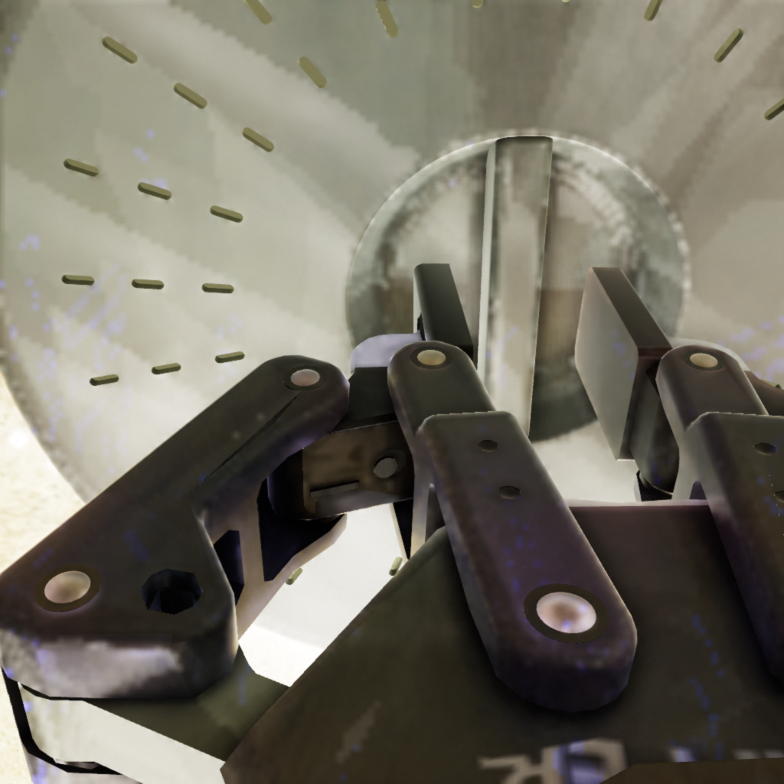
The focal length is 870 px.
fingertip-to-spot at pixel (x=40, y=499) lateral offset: 140mm left.
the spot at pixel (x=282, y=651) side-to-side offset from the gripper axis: 63mm left.
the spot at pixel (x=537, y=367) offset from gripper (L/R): 9mm right.
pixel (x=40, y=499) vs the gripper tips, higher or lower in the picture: Lower.
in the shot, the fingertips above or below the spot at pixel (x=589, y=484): Above.
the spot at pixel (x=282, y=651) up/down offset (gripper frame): 180mm down.
